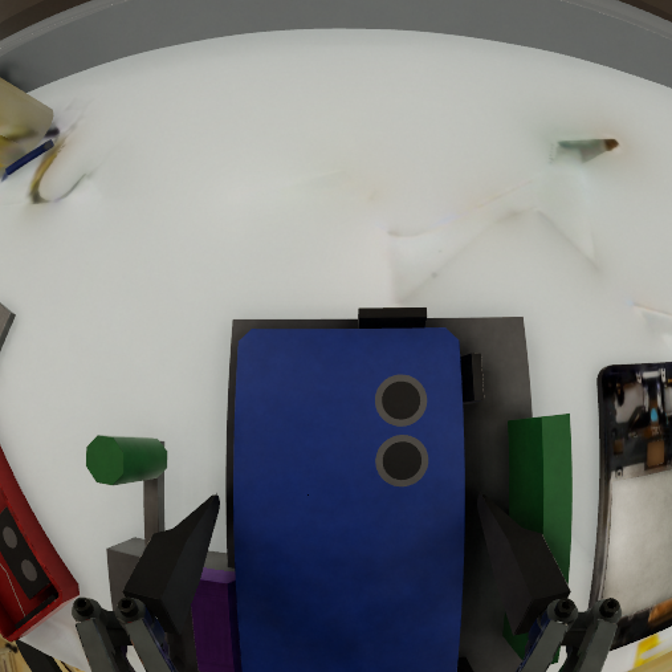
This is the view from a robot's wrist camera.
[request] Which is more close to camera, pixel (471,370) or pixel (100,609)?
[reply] pixel (100,609)
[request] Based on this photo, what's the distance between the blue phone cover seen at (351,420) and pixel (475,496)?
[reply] 0.062 m
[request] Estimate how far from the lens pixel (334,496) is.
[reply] 0.134 m
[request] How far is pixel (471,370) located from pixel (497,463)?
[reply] 0.044 m
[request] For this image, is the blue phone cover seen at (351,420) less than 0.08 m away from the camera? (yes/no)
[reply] no
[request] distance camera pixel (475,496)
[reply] 0.146 m
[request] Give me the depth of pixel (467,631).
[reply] 0.131 m
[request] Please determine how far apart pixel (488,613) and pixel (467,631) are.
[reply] 0.012 m
